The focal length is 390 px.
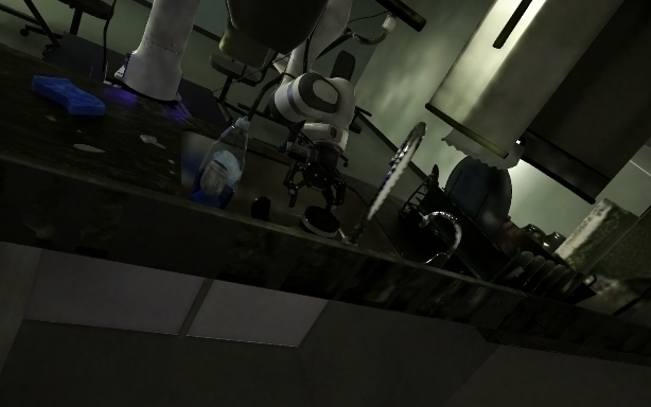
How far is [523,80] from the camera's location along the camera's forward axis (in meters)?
0.557

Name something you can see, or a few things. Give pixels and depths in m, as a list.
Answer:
- bottle (227, 155): 0.883 m
- faucet spout (364, 220): 0.656 m
- blue sponge (69, 99): 0.726 m

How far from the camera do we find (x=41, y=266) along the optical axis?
1.092m

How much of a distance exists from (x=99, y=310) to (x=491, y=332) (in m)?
1.132

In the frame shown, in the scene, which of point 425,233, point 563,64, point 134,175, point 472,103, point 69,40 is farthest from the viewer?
point 69,40

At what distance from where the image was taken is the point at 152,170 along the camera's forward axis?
27.45 inches

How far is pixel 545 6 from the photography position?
0.538m

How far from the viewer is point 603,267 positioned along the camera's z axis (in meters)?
1.244

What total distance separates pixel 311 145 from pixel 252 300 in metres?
0.708

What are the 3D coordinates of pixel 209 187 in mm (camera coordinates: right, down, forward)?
(-270, -38, 914)

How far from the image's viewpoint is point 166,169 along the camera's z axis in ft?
2.383

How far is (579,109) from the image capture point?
808 mm

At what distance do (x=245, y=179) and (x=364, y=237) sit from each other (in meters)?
0.362

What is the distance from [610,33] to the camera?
2.462 feet

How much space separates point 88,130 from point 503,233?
3.655 ft

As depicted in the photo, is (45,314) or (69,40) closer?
(45,314)

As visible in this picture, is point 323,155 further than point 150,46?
No

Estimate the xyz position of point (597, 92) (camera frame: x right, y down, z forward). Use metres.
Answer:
(0.547, -0.223, 0.787)
